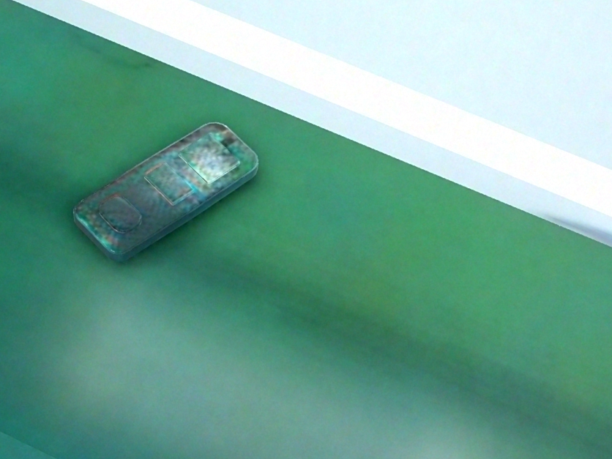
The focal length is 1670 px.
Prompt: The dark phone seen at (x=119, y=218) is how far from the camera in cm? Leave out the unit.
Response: 98.5

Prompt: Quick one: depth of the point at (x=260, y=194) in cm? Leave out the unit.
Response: 102.2

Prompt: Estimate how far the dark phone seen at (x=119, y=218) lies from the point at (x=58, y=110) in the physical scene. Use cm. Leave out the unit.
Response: 10.3

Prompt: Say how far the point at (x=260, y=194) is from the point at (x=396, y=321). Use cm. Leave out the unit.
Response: 12.0

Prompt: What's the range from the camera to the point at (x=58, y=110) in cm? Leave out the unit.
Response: 104.8

